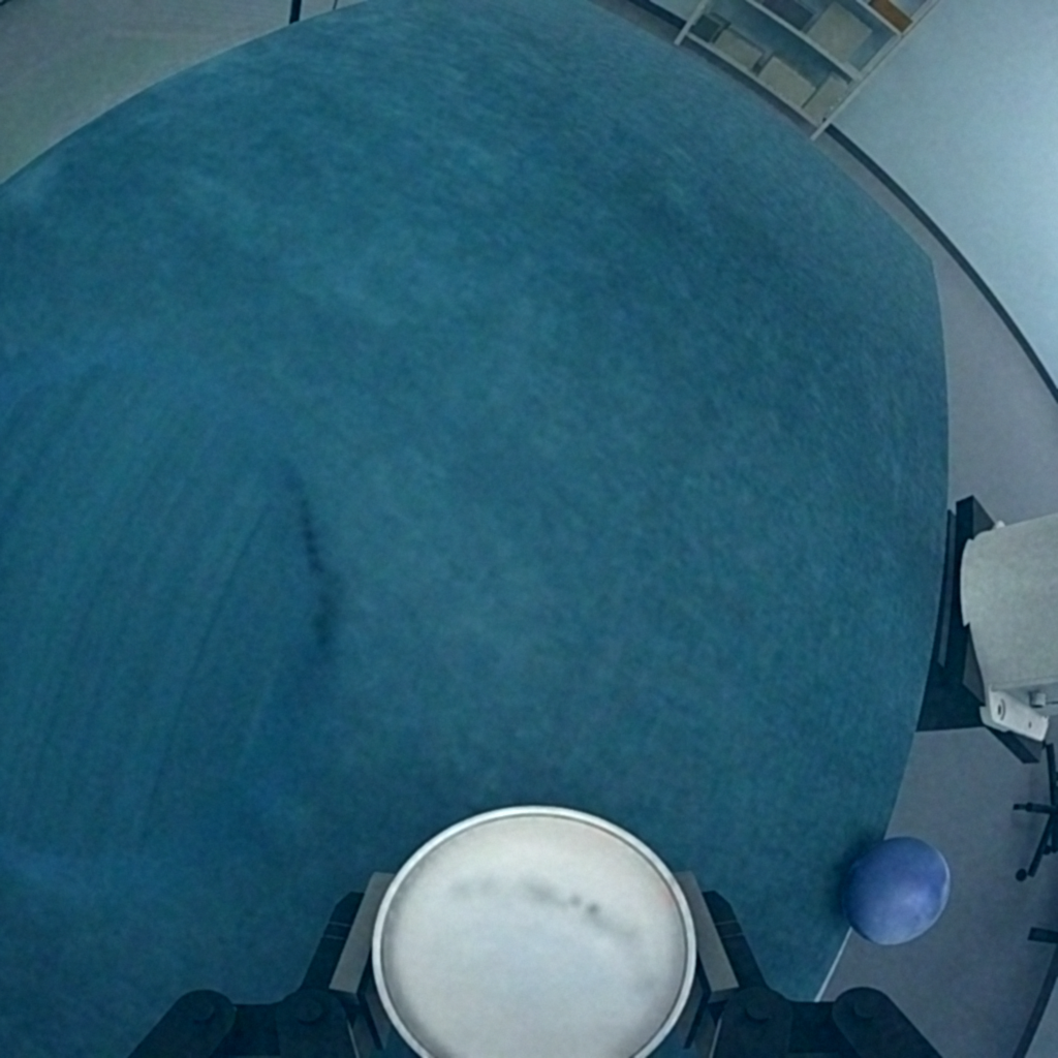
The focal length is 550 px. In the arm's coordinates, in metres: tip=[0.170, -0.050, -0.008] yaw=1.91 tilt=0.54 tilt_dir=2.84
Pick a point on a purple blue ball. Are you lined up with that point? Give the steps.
Purple blue ball: pixel (881, 890)
Going straight down, the gripper lands at: (483, 862)
Gap right in the picture: about 0.202 m
Gap up in the picture: about -0.063 m
Picture right, in the arm's axes = (cos(yaw), sin(yaw)) = (cos(1.91), sin(1.91)) = (-0.333, 0.943)
Picture up, in the arm's axes = (-sin(yaw), cos(yaw)) = (-0.943, -0.333)
Move = gap right * picture right + gap up * picture up = 0.202 * (-0.333, 0.943) + (-0.063) * (-0.943, -0.333) = (-0.008, 0.211) m
Target = tip + move = (0.170, -0.050) + (-0.008, 0.211) = (0.162, 0.161) m
Distance to move = sqrt((-0.008)^2 + 0.211^2) = 0.211 m
Lined up (within 0.02 m)? 0.211 >= 0.02, so no
